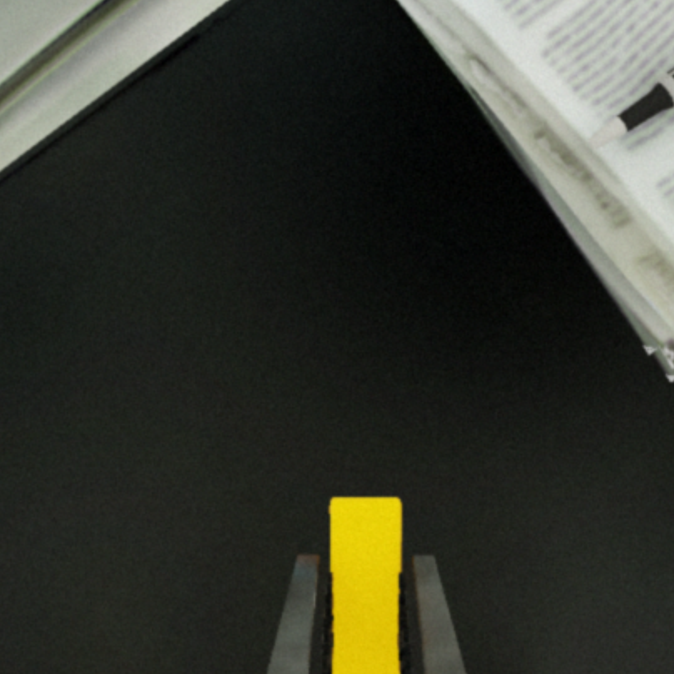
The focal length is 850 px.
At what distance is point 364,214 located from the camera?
29.2cm

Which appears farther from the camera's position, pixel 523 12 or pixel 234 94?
pixel 234 94

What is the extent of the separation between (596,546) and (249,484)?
0.412 ft

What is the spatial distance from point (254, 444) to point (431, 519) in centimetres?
6.8

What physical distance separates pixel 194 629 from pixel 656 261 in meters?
0.203

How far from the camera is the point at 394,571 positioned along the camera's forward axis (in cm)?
18.0

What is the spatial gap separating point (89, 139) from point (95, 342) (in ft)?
0.228

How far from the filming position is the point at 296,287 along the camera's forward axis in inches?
11.61

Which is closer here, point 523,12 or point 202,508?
point 523,12

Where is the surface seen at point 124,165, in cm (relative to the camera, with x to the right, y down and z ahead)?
(-7.2, -5.8, 29.2)

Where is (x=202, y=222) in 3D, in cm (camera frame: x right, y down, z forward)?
(-4.6, -3.9, 29.3)

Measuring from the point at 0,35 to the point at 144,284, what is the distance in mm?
92

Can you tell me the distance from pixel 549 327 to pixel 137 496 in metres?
0.156

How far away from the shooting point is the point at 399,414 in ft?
0.978

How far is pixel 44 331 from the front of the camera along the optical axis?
0.298 metres

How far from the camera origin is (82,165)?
0.960ft

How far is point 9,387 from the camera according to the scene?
11.83 inches

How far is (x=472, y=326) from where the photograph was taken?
29.5cm

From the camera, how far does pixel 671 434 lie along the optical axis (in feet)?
0.972

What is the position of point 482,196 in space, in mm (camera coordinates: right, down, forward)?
(50, -48, 290)
